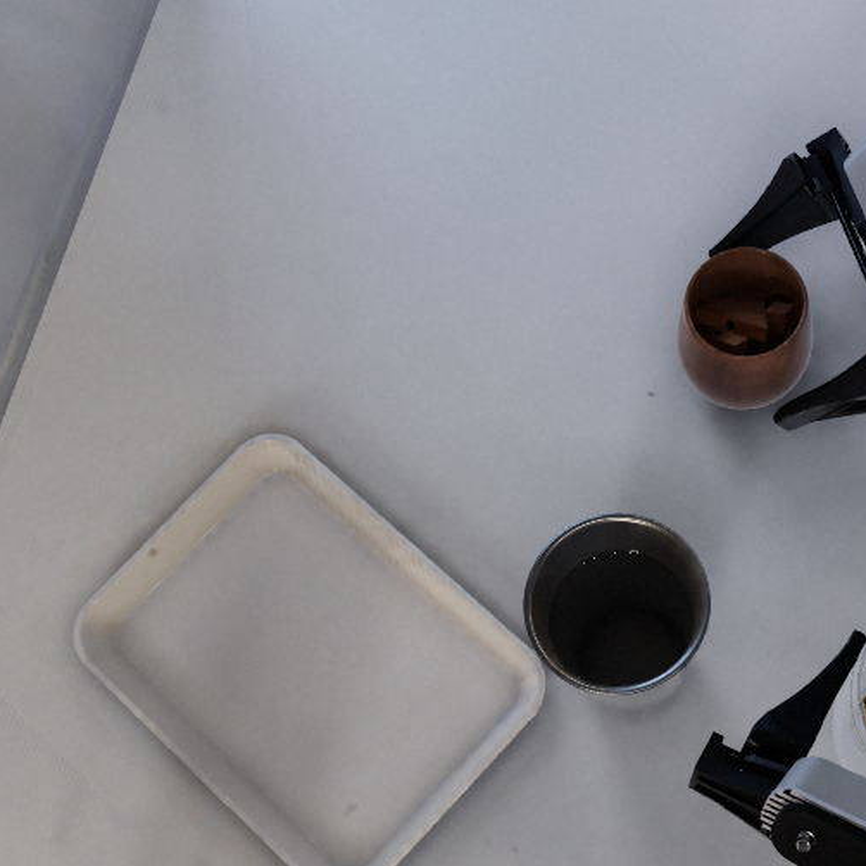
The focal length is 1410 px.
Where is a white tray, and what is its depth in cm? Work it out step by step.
Position in the image: (285, 704)
Edge pixels: (165, 522), (455, 801)
Span in the image = √((455 - 165)² + (801 - 522)²) = 402 px
True span ≈ 23.8 cm
Depth = focal length · true span / span in the image = 1410 · 23.8 / 402 = 83.5 cm
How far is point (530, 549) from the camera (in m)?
0.814
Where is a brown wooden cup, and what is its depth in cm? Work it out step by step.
Position in the image: (734, 264)
Edge pixels: (744, 246), (744, 408)
Span in the image = 408 - 246 = 162 px
True span ≈ 8.8 cm
Depth = focal length · true span / span in the image = 1410 · 8.8 / 162 = 76.6 cm
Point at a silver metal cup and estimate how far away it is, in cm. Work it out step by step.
Position in the image: (635, 642)
Edge pixels: (572, 685), (662, 523)
Span in the image = √((662 - 572)² + (685 - 523)²) = 185 px
True span ≈ 9.0 cm
Depth = focal length · true span / span in the image = 1410 · 9.0 / 185 = 68.6 cm
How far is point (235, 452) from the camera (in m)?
0.821
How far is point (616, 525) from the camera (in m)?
0.687
